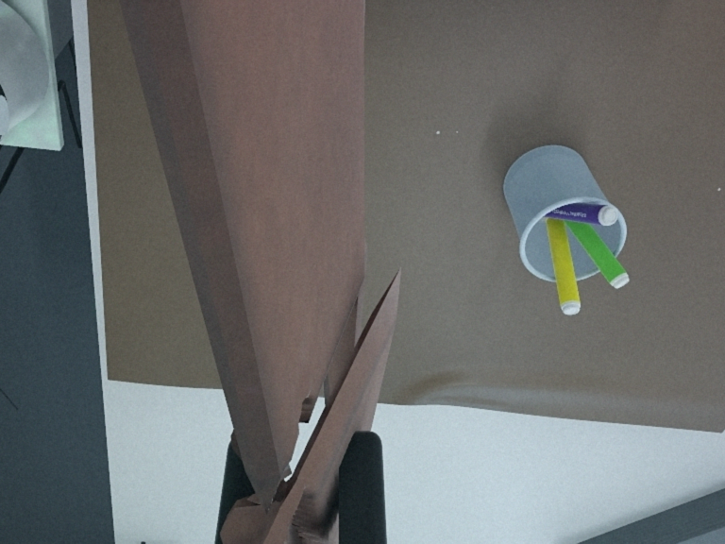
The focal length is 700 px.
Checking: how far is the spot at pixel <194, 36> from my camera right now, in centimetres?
4.5

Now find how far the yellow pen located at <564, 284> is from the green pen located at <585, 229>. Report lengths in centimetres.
5.4

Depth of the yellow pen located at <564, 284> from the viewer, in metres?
0.621

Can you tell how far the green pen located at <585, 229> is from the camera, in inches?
24.7

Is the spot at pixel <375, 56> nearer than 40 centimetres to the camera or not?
No.

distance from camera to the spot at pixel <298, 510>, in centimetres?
9.4

